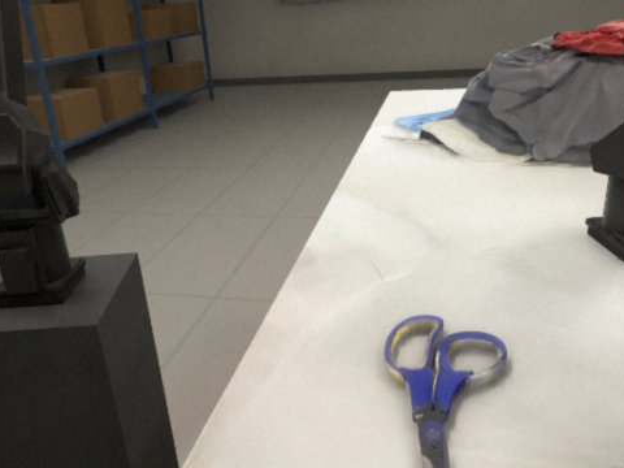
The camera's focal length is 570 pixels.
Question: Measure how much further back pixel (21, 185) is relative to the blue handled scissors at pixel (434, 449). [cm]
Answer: 12.3

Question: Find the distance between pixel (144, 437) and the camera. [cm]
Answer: 55.9

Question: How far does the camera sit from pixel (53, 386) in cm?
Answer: 47.0

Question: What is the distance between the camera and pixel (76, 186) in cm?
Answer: 50.0

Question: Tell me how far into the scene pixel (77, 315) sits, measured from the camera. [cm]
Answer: 46.5

